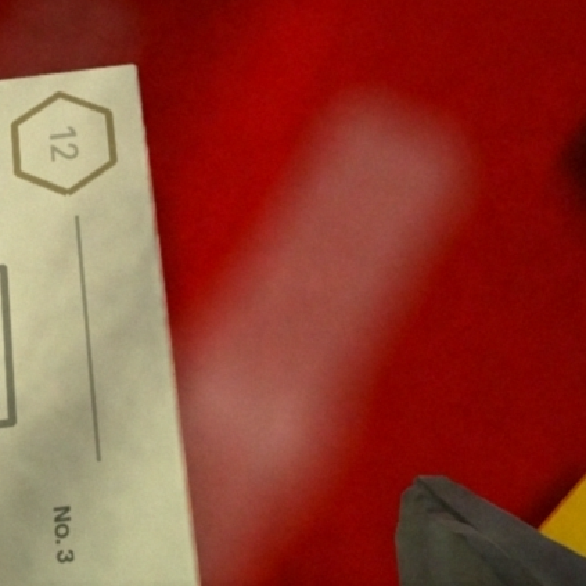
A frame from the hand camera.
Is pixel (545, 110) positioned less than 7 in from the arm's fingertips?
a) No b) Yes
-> b
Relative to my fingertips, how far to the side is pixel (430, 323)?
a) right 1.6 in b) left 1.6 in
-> a
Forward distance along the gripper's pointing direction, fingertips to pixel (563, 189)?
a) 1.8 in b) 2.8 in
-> b
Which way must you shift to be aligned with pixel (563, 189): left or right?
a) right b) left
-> a
